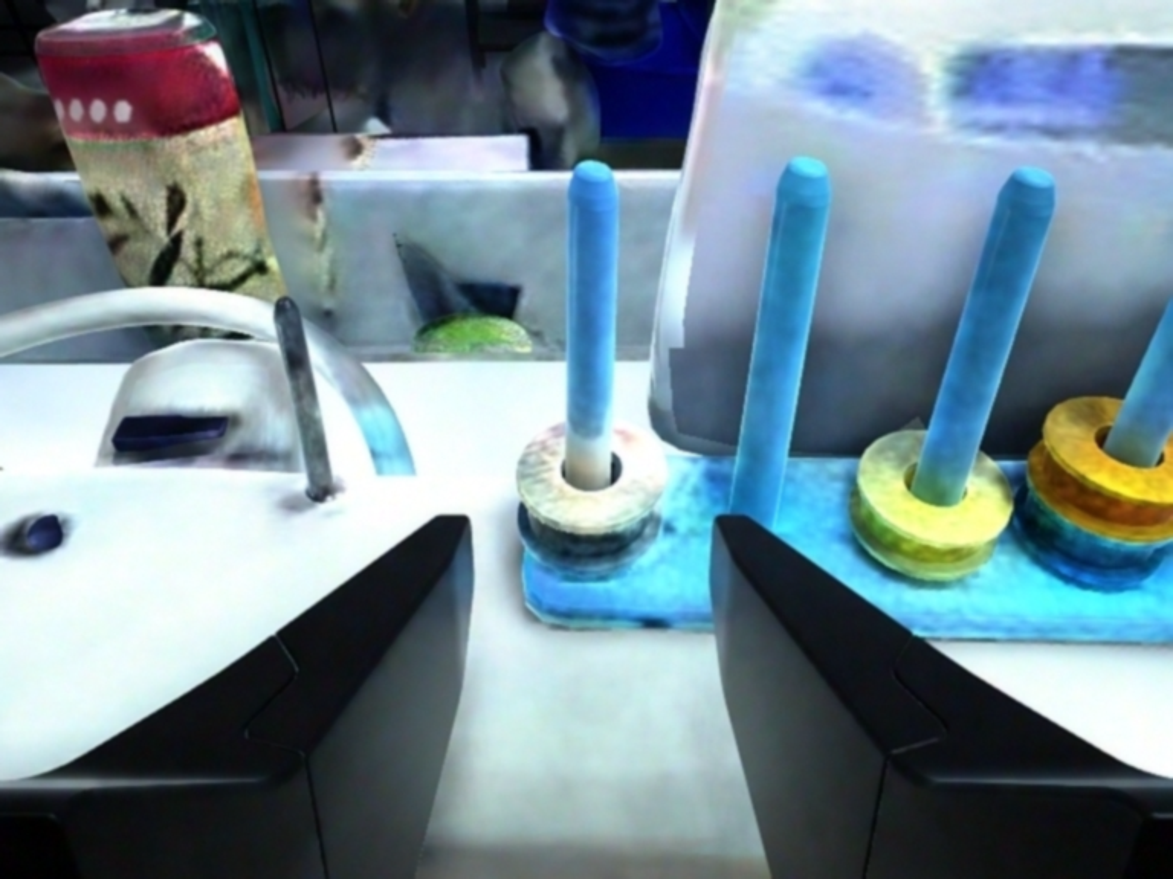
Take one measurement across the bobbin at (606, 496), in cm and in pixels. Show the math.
Physical size ~ 2.0 cm
Edges: (520, 500), (662, 495)
Size in pixels = sqrt((662 - 520)**2 + (500 - 495)**2) = 142 px
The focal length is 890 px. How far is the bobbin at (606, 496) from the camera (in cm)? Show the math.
Depth = focal length * physical size / size in pixels = 890 * 2.0 / 142 = 12.5 cm
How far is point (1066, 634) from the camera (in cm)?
13.0
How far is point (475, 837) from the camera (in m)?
0.115
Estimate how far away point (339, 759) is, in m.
0.066
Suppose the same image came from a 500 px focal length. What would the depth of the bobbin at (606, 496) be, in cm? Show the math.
Depth = focal length * physical size / size in pixels = 500 * 2.0 / 142 = 7.0 cm
